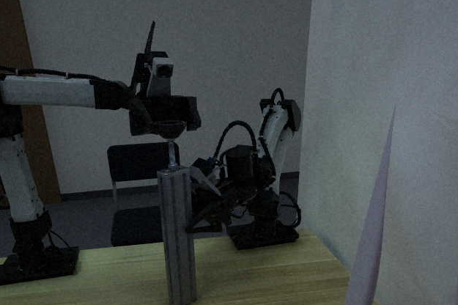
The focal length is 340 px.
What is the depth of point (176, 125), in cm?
58.4
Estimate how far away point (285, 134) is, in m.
0.951
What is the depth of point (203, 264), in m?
0.901
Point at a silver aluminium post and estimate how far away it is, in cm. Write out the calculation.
Position in the image: (182, 206)
Opposite edges: (163, 239), (193, 237)
Size in the image = sqrt((193 - 163)^2 + (239 - 237)^2) = 30 px
Actual size ≈ 6.2 cm
Distance from the camera = focal length * actual size / size in the image = 340 * 6.2 / 30 = 70.3 cm
